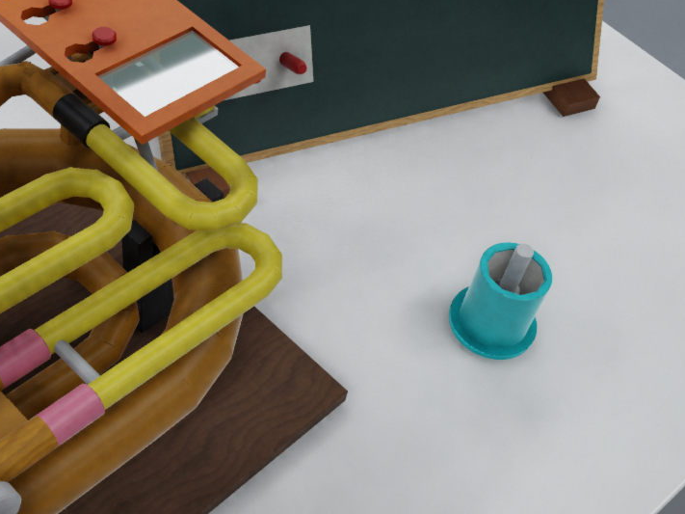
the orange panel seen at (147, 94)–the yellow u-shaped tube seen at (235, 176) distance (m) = 0.050
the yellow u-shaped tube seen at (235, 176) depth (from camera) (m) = 0.414
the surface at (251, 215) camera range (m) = 0.605
